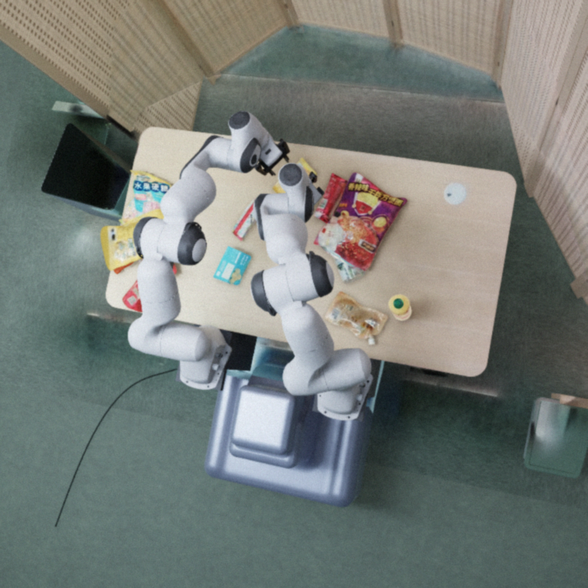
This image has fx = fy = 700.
Query: What depth does the camera see the large purple snack bag near <361, 224> at?
Result: 2.34 meters
Query: What's the distance from my viewpoint to the yellow bottle near <405, 315>?
Result: 2.18 meters
Query: Using depth, how far is the spot at <252, 391> from the blue box near <238, 262>?
Result: 0.45 meters
Query: Please report the distance between the lens and the blue box near <238, 262>.
Result: 2.43 meters
Query: Depth of the spot at <131, 339> from the viewer?
Result: 2.10 meters
Query: What's the range from the camera to the red snack packet near <330, 206>?
Result: 2.40 meters
Query: How far off is the pale green packet near <346, 272> from whoever took this picture?
Result: 2.36 meters
Query: Need depth of the brown pouch near <363, 317> from the camera.
Result: 2.32 meters
